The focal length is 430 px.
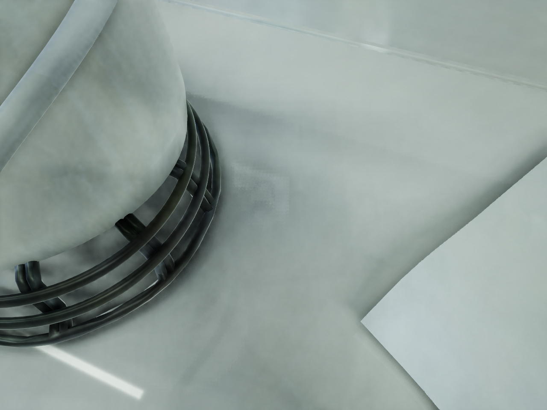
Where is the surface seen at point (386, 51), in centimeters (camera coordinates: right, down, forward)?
(7.6, -10.3, 29.1)

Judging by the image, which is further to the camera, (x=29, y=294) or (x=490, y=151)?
(x=490, y=151)

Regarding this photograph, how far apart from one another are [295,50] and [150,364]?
215mm

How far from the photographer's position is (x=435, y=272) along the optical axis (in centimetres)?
18.5

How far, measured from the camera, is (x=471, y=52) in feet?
0.901

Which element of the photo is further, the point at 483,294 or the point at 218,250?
the point at 218,250

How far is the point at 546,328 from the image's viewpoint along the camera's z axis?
0.592ft

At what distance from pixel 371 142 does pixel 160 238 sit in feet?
0.431

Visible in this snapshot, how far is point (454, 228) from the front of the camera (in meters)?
0.224

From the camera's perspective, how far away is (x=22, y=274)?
0.174m

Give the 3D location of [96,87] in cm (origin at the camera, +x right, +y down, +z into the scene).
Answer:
(-5.5, -3.7, 13.5)

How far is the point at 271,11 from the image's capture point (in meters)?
0.308

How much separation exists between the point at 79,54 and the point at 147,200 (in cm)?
14.1

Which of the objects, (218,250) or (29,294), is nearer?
(29,294)

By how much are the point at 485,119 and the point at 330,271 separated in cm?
13.7

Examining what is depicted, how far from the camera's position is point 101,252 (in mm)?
225

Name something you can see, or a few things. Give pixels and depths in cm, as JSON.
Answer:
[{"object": "black wire stand", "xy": [59, 326], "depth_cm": 19.5}, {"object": "white cable", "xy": [27, 109], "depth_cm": 9.9}]

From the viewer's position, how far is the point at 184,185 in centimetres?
20.1
